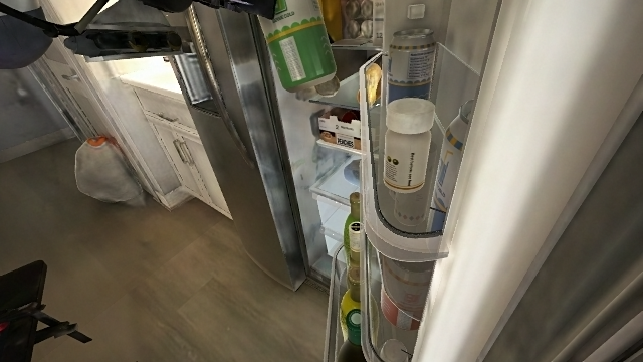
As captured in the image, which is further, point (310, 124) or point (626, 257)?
point (310, 124)

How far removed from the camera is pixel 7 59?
265 mm

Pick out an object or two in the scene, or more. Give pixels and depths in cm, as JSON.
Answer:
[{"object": "soda can", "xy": [402, 64], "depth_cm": 37.9}, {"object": "small white bottle", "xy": [399, 147], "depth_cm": 26.1}, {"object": "green can", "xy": [294, 33], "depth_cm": 26.9}]

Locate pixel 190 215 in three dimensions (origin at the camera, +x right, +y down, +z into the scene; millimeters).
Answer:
(-939, 248, 1944)

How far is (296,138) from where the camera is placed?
95.8cm

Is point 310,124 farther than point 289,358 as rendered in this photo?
No

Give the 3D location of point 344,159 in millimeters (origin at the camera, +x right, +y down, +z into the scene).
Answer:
(105, -101, 1263)

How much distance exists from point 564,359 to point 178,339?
1.52 m

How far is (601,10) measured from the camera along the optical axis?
68 millimetres

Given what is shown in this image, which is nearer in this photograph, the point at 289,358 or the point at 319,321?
the point at 289,358

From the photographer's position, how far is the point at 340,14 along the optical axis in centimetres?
75.8

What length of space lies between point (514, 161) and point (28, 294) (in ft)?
3.21

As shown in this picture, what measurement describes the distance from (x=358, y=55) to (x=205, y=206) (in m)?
1.52

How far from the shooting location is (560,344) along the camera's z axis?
111mm

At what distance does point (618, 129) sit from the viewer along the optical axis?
0.08 m

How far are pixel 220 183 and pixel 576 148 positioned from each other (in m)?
1.26

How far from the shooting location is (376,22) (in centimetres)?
67.4

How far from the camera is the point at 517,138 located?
0.09 m
